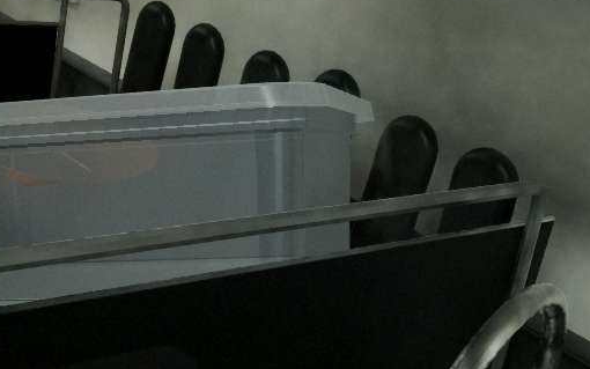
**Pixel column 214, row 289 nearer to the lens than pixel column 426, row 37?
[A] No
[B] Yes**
[B]

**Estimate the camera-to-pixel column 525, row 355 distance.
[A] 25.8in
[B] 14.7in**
[B]

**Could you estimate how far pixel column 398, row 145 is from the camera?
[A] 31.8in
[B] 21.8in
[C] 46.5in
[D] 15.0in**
[D]

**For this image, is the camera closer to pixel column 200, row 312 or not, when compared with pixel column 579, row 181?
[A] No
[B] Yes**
[B]

